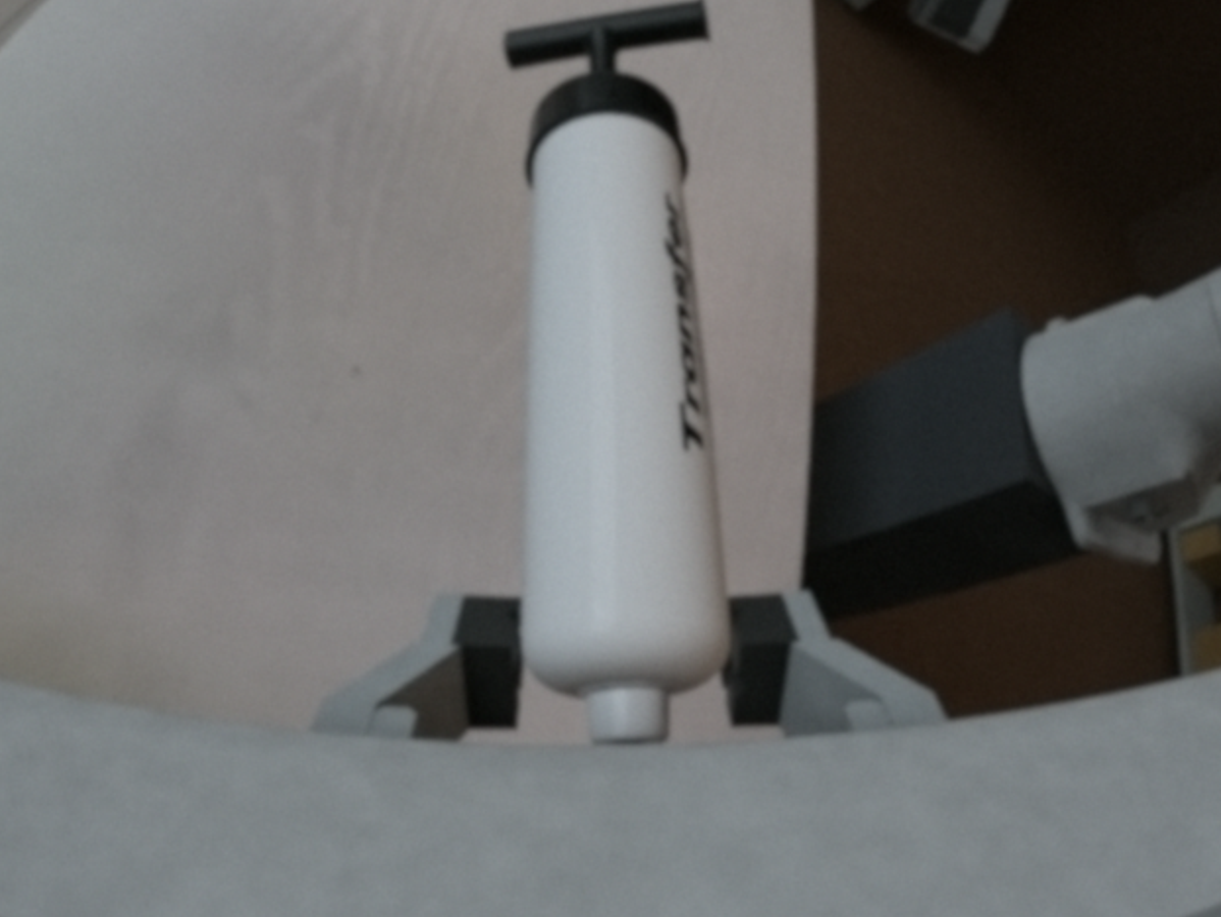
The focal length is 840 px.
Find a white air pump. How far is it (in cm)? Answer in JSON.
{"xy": [597, 177], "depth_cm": 17.1}
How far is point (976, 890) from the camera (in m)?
0.064
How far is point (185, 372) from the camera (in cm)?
28.9
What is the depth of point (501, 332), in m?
0.379
